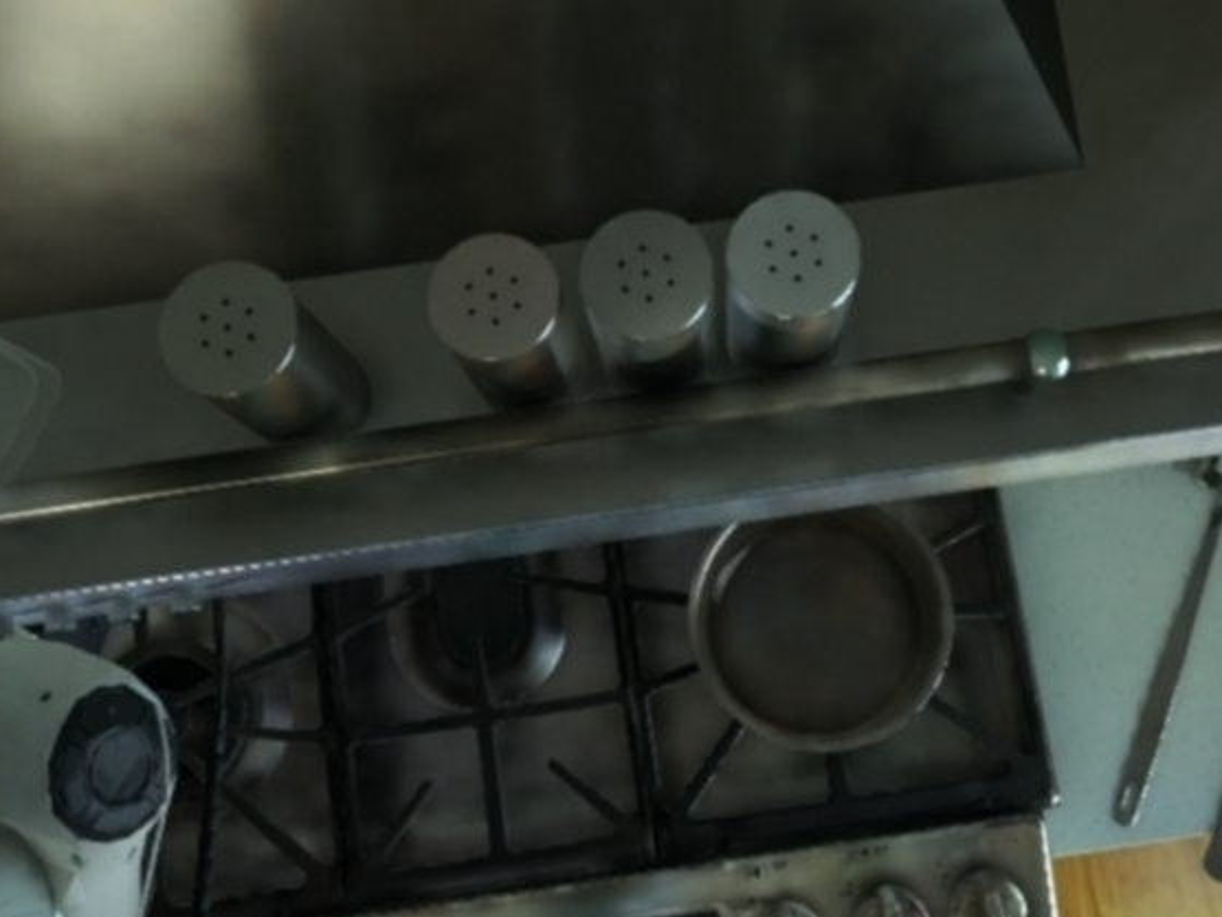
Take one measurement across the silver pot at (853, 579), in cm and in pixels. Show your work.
Real size ≈ 17.2 cm
Edge pixels: (692, 650), (953, 613)
Size in the image = √((953 - 692)² + (650 - 613)²) = 264 px
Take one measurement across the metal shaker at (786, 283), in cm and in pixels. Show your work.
Real size ≈ 2.9 cm
Edge pixels: (727, 283), (854, 283)
Size in the image = 854 - 727 = 127 px
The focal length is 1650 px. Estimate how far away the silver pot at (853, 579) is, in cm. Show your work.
Depth = focal length × real size / size in the image = 1650 × 17.2 / 264 = 107.5 cm
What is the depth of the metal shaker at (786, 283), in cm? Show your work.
Depth = focal length × real size / size in the image = 1650 × 2.9 / 127 = 37.7 cm
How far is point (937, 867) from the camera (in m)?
1.156
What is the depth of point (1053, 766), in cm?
118.6
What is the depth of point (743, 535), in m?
1.159
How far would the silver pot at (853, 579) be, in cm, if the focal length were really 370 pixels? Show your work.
Depth = focal length × real size / size in the image = 370 × 17.2 / 264 = 24.1 cm
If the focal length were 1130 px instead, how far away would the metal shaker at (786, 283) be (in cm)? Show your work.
Depth = focal length × real size / size in the image = 1130 × 2.9 / 127 = 25.8 cm
